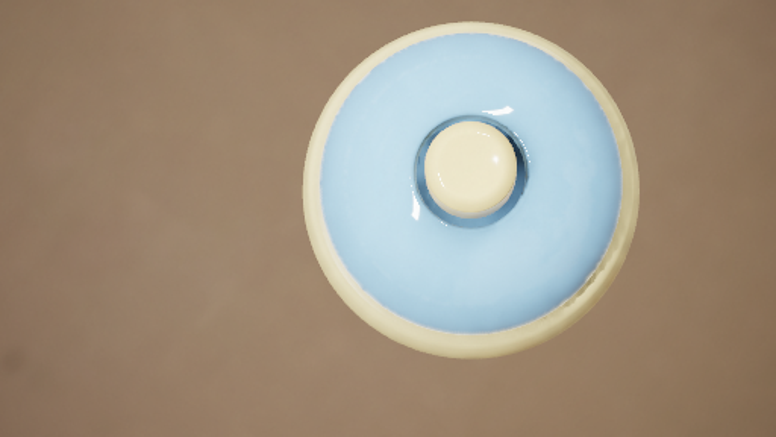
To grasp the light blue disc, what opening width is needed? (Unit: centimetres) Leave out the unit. 7
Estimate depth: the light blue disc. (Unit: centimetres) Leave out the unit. 55
